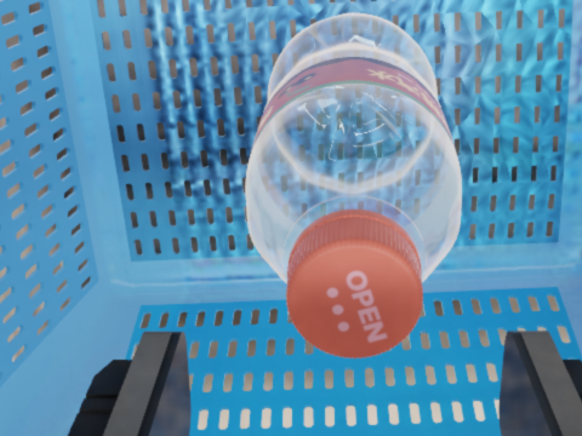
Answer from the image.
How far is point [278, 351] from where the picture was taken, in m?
Close to 0.338 m.
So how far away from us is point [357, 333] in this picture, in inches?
About 7.2 in.
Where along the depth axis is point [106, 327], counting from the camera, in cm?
Estimated at 35.5 cm.
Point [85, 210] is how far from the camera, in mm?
Around 349 mm.
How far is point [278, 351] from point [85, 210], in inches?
About 3.7 in, straight-line.
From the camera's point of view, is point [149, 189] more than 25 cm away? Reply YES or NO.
YES
